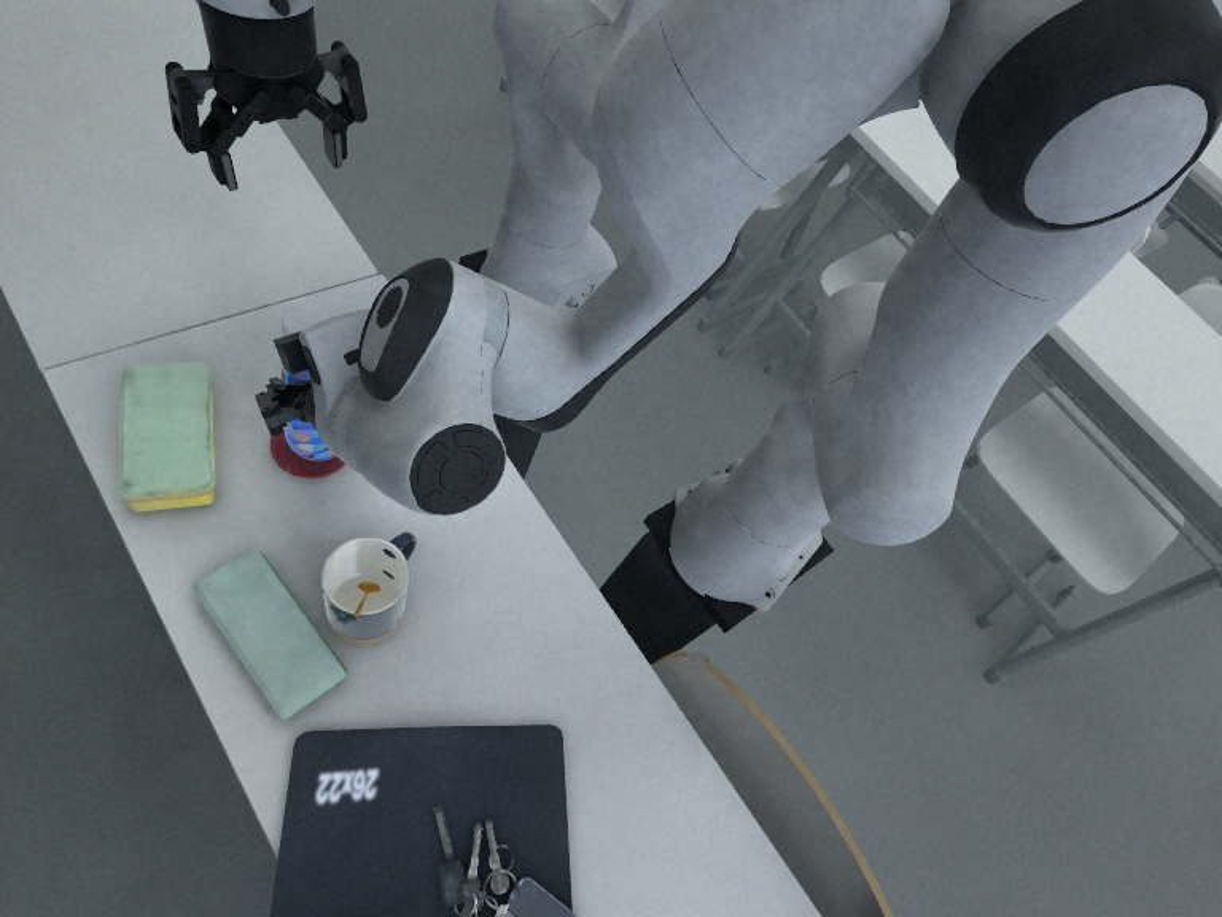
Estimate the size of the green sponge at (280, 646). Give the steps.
Actual size ≈ 16.1 cm
Opposite edges: (225, 565), (316, 698)
Size in the image = √((316 − 225)² + (698 − 565)²) = 161 px
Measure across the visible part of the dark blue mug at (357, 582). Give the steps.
Actual size ≈ 7.9 cm
Opposite edges: (321, 576), (407, 591)
Size in the image = √((407 − 321)² + (591 − 576)²) = 87 px
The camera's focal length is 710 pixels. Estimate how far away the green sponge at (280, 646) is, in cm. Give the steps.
Depth = focal length × actual size / size in the image = 710 × 16.1 / 161 = 71.0 cm
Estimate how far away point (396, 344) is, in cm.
47.9
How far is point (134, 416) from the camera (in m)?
0.738
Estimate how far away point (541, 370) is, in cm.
53.4
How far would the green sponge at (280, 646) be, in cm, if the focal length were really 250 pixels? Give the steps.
Depth = focal length × actual size / size in the image = 250 × 16.1 / 161 = 25.0 cm
